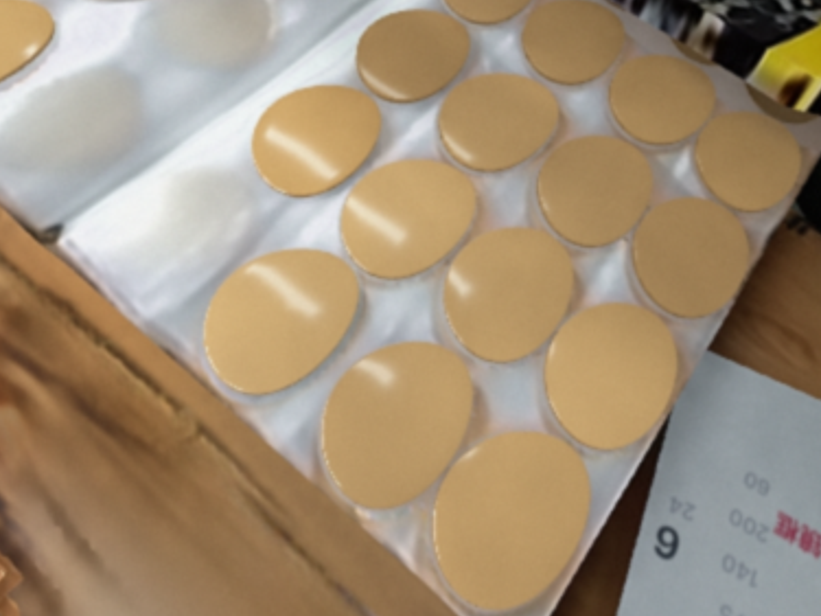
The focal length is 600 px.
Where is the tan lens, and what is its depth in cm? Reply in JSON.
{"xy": [320, 143], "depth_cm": 19.4}
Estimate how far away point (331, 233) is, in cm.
18.6
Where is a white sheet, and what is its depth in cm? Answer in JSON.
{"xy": [117, 185], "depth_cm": 18.9}
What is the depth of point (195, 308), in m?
0.17
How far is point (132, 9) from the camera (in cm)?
21.3
